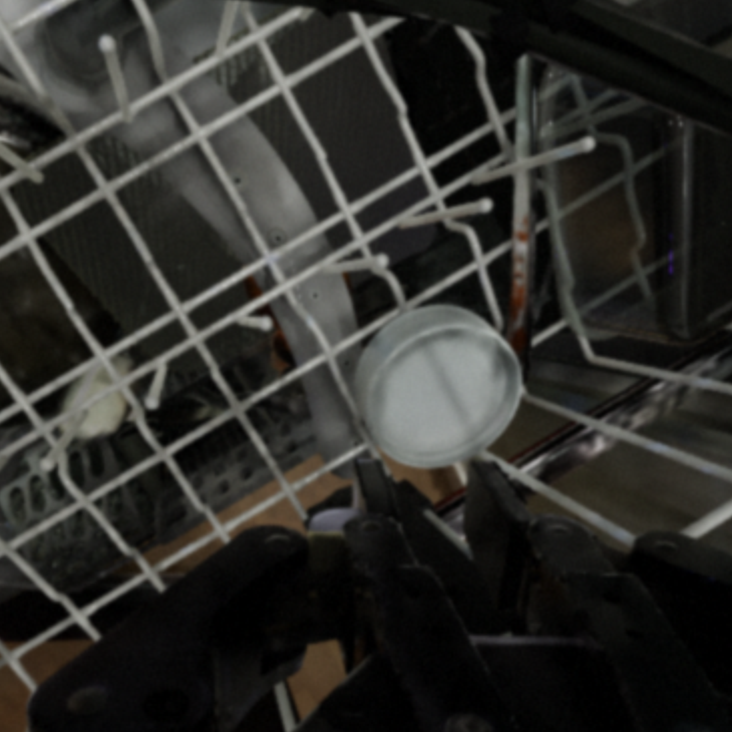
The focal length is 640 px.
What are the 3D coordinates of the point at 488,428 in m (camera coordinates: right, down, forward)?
(0.057, 0.034, 0.316)

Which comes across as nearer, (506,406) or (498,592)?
(498,592)

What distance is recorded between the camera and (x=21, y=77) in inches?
11.13

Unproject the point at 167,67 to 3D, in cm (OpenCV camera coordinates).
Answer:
(-8.9, -12.7, 29.9)

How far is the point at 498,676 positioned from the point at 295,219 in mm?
267

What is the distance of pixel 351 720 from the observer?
76 millimetres

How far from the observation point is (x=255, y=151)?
1.030 feet

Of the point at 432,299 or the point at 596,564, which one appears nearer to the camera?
the point at 596,564

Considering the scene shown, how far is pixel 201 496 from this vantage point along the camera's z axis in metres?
0.428

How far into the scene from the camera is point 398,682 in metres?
0.076

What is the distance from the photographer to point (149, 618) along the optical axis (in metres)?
0.089

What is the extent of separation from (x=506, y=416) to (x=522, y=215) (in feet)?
0.291

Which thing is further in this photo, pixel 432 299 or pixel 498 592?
pixel 432 299

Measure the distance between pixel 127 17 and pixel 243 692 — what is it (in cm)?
26.1

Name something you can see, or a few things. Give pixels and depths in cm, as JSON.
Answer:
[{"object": "dishwasher rack", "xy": [129, 65], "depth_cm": 29.2}]

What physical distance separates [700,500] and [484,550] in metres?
0.282

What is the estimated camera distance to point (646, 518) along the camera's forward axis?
0.461 metres

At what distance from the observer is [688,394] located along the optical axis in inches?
12.44
